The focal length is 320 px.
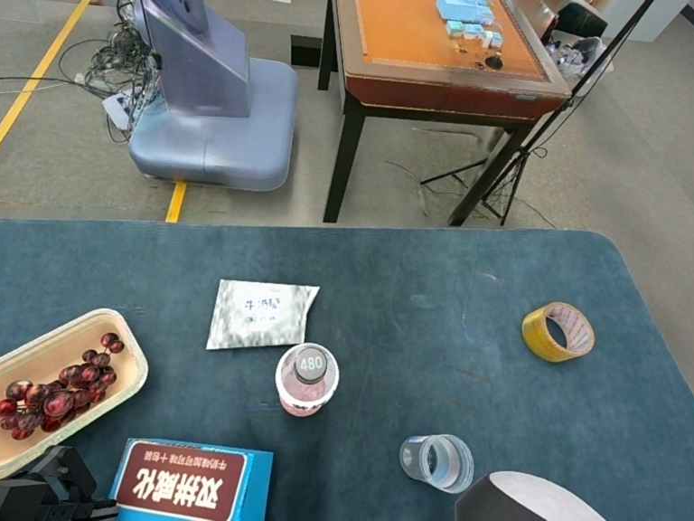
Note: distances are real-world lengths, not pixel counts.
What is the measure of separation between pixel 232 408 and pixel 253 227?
0.305m

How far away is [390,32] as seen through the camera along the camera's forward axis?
101.6 cm

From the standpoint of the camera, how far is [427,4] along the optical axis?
1139mm

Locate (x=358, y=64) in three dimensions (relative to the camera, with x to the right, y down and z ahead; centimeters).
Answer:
(3.1, -54.0, 89.3)

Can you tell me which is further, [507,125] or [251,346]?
[507,125]

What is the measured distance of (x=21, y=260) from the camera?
50.7 cm

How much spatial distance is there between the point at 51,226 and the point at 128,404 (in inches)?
13.32

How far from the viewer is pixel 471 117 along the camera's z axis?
3.505 feet

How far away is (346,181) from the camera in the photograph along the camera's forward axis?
1.300 meters

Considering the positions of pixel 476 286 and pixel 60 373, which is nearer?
pixel 60 373

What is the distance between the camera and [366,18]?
40.69 inches

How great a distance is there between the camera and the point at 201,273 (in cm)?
54.1

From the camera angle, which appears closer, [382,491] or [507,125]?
[382,491]

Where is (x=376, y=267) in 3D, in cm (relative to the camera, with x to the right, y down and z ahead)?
(5.4, 1.3, 59.7)

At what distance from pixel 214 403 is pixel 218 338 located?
8.9 cm

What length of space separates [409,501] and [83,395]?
1.453ft

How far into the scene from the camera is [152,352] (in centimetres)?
47.3

